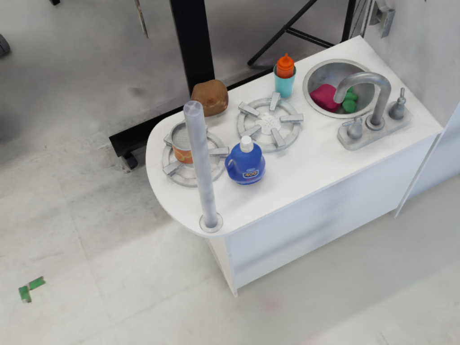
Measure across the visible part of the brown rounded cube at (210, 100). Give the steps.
Physical span ~ 7.2 cm
Edge pixels: (205, 81), (214, 115)
Apparent span = sqrt((214 - 205)**2 + (115 - 81)**2) = 35 px
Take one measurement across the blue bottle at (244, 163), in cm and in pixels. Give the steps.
Physical span ~ 7.4 cm
Edge pixels: (226, 170), (263, 156)
Apparent span = sqrt((263 - 226)**2 + (170 - 156)**2) = 40 px
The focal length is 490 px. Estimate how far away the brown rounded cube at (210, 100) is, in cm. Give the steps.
Depth = focal length * physical span / apparent span = 490 * 7.2 / 35 = 100.8 cm
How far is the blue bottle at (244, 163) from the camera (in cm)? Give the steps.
Depth = focal length * physical span / apparent span = 490 * 7.4 / 40 = 90.7 cm
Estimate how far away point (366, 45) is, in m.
1.124
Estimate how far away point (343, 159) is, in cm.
97.8
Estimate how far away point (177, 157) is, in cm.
96.3
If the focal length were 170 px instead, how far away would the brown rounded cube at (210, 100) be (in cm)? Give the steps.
Depth = focal length * physical span / apparent span = 170 * 7.2 / 35 = 35.0 cm
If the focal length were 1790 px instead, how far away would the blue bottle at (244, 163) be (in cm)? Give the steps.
Depth = focal length * physical span / apparent span = 1790 * 7.4 / 40 = 331.1 cm
